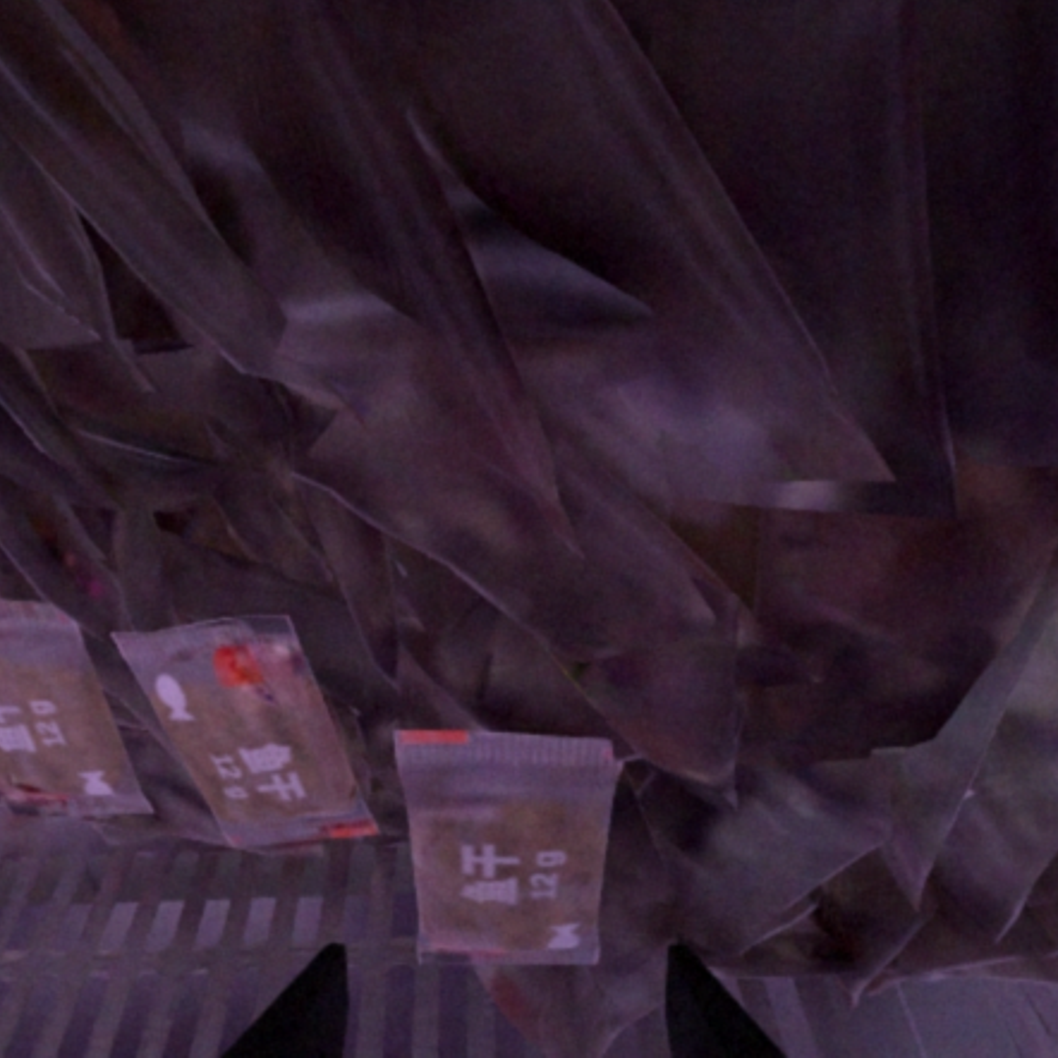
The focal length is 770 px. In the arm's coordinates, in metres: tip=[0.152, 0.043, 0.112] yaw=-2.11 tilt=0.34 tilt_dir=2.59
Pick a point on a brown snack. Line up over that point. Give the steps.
Brown snack: at (46, 726)
Where the gripper would land: (507, 888)
Error right in the image ≈ -0.108 m
Error up in the image ≈ -0.005 m, ignoring height (the point only appears above the landing spot because of the viewpoint)
Image right, in the arm's axes = (cos(yaw), sin(yaw)) = (cos(-2.11), sin(-2.11)) = (-0.513, -0.858)
Image up, in the arm's axes = (-sin(yaw), cos(yaw)) = (0.858, -0.513)
Move = error right × image right + error up × image up = -0.108 × (-0.513, -0.858) + (-0.005) × (0.858, -0.513) = (0.051, 0.095) m
Goal = tip + move = (0.152, 0.043) + (0.051, 0.095) = (0.203, 0.138) m
Distance to move = √(0.051² + 0.095²) = 0.108 m
Lined up to begin with (within 0.02 m)? 0.108 ≥ 0.02, so no
